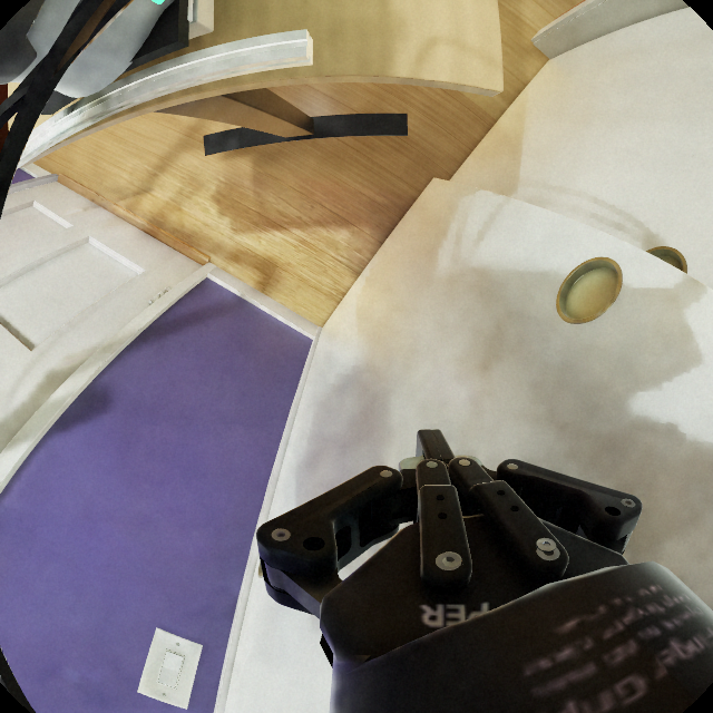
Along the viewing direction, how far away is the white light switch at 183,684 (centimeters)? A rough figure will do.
28

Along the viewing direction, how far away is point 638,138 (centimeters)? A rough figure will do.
24

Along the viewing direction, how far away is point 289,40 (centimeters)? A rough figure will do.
16

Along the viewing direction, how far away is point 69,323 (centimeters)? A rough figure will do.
61

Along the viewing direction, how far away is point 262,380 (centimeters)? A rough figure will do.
91

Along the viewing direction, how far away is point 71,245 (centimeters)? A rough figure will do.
77

